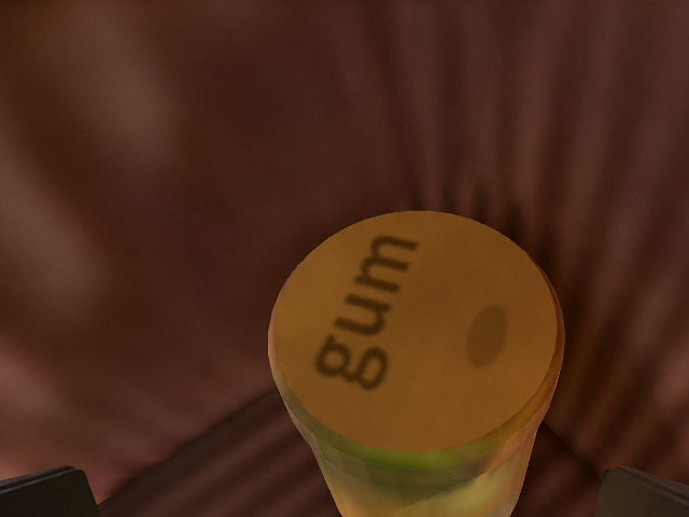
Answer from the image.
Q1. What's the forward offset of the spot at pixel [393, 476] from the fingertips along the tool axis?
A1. 26 millimetres.

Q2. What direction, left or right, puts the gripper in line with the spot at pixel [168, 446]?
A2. Left.

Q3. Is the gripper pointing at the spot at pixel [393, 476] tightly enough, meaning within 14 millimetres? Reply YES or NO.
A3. NO.

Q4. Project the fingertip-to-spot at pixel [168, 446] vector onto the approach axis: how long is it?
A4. 86 millimetres.

